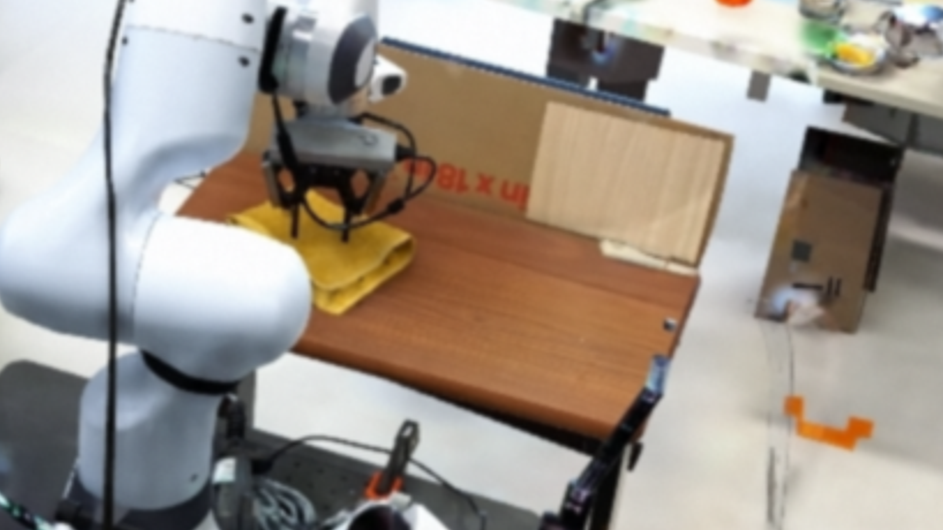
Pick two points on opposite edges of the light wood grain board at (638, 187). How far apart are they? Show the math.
Actual size ≈ 21.4 cm
Endpoints: (535, 163), (709, 204)
Size in the image = sqrt((709 - 535)^2 + (204 - 163)^2) = 179 px
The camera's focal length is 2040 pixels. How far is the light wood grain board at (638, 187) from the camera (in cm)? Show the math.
Distance from the camera = focal length * actual size / size in the image = 2040 * 21.4 / 179 = 243.9 cm
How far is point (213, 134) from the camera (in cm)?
158.3
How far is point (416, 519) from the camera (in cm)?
179.4
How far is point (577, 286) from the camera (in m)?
2.34
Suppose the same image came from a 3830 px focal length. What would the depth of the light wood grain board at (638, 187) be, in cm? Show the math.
Distance from the camera = focal length * actual size / size in the image = 3830 * 21.4 / 179 = 457.9 cm
